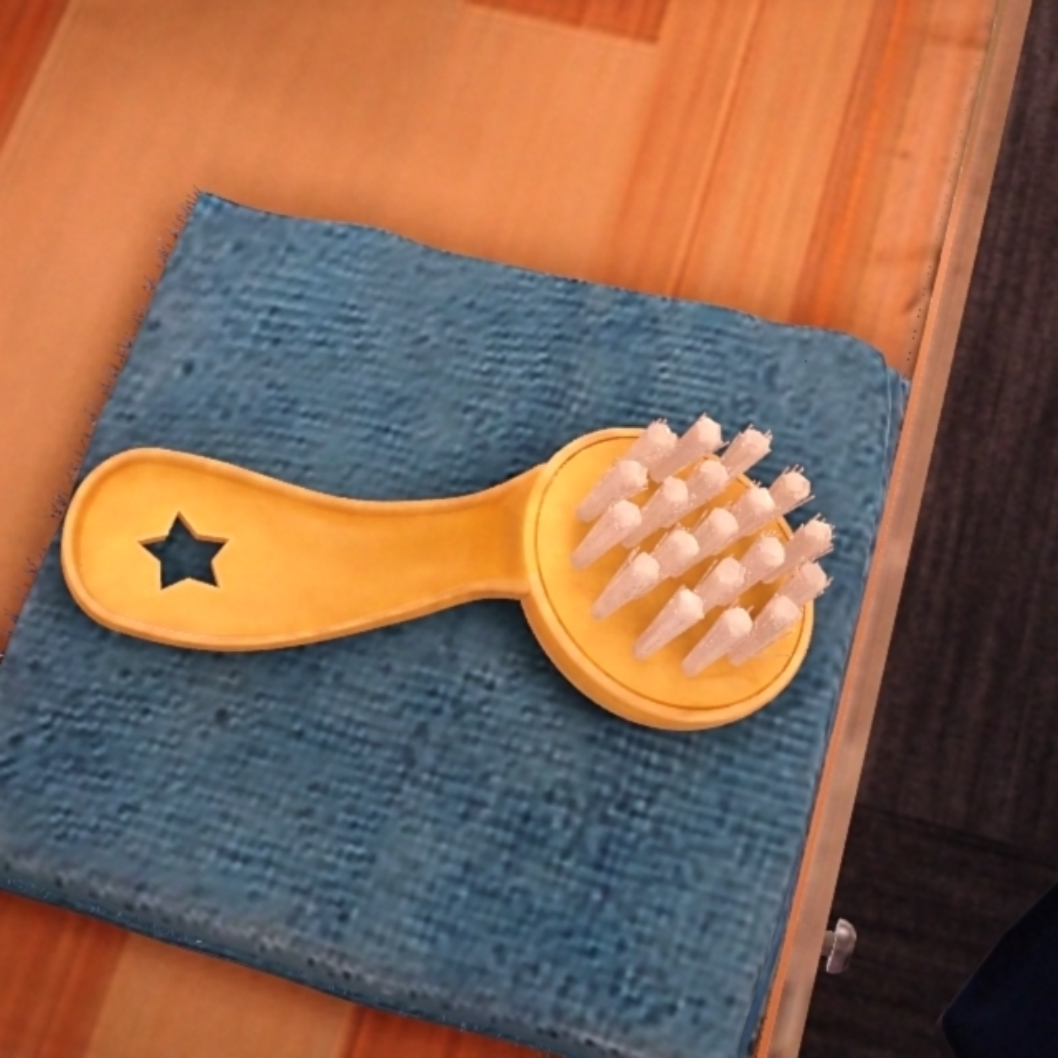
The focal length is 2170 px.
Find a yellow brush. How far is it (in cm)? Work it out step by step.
Location: (642, 632)
Endpoints: (94, 470), (819, 594)
Size in pixels = √((819 − 94)² + (594 − 470)²) = 736 px
Real size ≈ 9.6 cm
Depth = focal length × real size ÷ size in pixels = 2170 × 9.6 ÷ 736 = 28.3 cm
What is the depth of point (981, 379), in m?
0.895
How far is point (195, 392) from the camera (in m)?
0.299
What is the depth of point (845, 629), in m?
0.285
